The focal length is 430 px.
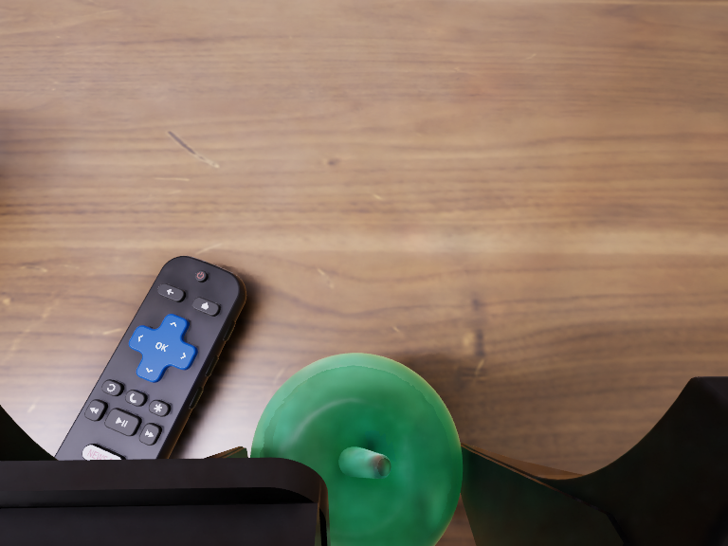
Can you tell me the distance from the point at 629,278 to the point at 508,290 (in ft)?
0.21

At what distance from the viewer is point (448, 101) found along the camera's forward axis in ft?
0.83

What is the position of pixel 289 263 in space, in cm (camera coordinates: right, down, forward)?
(-3.8, -0.5, 22.0)

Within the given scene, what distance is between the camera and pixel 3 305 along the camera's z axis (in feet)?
0.69

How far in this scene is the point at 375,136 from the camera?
24.5 cm

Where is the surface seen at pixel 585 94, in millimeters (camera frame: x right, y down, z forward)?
(133, -107, 257)

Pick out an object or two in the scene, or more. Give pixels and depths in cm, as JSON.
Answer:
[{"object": "black tv remote", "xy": [163, 377], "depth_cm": 18.3}]

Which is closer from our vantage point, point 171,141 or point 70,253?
point 70,253

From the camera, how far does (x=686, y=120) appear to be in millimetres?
252

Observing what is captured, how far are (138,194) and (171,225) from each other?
0.03 metres

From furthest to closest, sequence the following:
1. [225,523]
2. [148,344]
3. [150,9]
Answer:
[150,9], [148,344], [225,523]

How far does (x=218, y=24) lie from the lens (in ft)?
0.88

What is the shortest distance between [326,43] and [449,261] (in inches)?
6.22

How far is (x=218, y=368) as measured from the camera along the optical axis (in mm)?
204

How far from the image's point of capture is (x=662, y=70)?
264 millimetres

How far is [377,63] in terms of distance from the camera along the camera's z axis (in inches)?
10.28

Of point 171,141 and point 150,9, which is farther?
point 150,9

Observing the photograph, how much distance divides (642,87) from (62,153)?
34.0 cm
